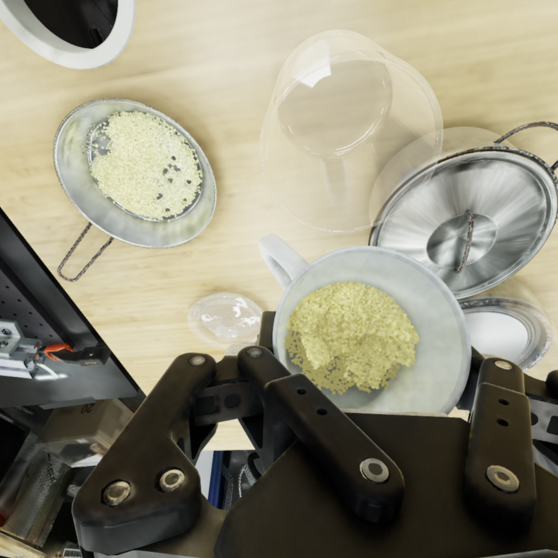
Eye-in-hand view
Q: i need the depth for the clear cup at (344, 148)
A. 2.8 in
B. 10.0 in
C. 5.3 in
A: B
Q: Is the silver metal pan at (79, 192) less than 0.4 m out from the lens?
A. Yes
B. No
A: A
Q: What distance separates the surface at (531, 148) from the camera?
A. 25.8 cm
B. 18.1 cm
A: A
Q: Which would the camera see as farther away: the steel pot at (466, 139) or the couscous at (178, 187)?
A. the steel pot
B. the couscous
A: B
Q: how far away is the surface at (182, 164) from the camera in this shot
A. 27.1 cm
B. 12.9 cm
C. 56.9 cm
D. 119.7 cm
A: A
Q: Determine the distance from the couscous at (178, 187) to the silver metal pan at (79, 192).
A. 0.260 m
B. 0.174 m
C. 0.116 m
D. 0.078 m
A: D
